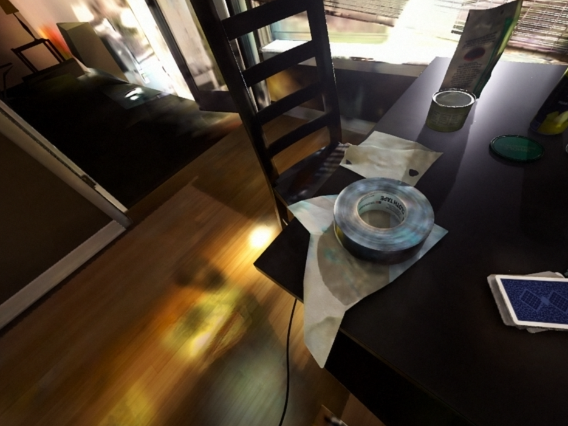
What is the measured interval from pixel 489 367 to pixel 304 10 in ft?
3.226

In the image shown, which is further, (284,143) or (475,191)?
(284,143)

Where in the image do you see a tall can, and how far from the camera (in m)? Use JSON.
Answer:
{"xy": [565, 106], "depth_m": 0.413}

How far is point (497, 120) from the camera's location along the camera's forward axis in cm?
52.0

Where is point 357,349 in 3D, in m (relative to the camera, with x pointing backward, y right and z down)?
(-0.546, 0.182, 0.331)

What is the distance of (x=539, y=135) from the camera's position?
1.527 ft

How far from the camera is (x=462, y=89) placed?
0.531 m

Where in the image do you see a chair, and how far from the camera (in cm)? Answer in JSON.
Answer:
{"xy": [312, 178], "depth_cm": 93.3}

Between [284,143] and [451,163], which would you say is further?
[284,143]

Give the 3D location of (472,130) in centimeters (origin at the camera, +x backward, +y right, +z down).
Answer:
(-51.4, 44.2, -19.2)

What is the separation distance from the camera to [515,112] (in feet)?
1.724

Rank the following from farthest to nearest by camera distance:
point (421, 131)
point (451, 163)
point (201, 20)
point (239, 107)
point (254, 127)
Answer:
point (254, 127)
point (239, 107)
point (201, 20)
point (421, 131)
point (451, 163)

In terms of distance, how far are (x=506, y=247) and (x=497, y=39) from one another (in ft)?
1.422

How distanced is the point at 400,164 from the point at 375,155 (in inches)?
2.24

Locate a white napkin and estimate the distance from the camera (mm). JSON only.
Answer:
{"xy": [337, 285], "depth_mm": 344}

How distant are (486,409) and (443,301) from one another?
0.378 ft

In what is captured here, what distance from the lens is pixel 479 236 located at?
14.02 inches

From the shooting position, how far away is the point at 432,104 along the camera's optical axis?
0.520 meters

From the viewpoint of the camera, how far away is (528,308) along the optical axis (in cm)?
26.8

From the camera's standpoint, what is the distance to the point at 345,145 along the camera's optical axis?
1.022 m
